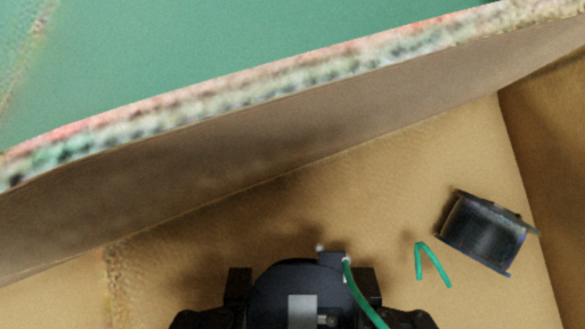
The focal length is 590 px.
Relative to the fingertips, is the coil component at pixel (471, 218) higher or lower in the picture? Higher.
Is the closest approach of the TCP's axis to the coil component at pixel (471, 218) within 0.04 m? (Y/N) N
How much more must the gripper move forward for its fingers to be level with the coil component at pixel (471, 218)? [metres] 0.032 m forward.
